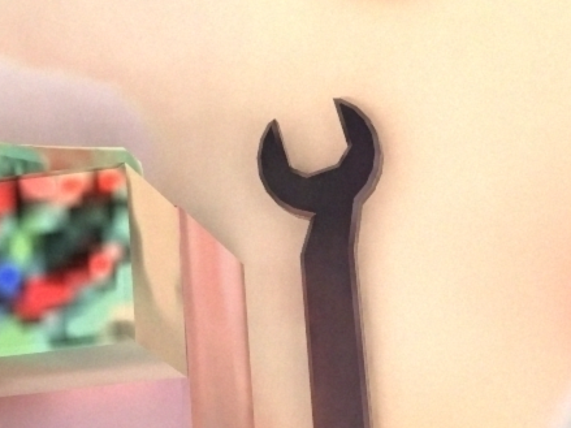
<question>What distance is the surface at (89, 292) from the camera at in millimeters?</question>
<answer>425 millimeters.</answer>
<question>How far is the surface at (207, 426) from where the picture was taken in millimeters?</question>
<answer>460 millimeters.</answer>
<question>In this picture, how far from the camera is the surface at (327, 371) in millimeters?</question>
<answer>489 millimeters.</answer>
